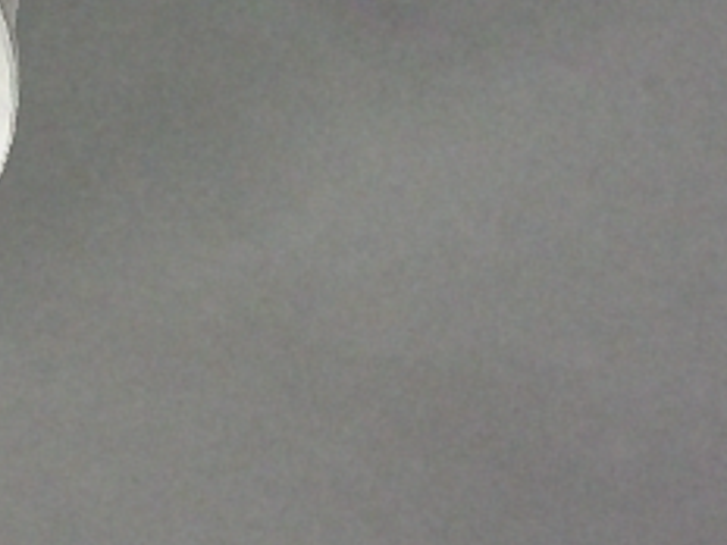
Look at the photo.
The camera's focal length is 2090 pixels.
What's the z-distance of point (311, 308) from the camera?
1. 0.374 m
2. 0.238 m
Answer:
1
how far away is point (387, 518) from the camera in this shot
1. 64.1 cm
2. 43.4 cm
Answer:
2
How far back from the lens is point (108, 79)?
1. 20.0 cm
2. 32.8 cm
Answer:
2
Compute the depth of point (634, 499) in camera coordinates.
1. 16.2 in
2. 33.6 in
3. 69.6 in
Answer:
1
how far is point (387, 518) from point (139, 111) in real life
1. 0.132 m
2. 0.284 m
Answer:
1
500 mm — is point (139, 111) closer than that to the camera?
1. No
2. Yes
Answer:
2
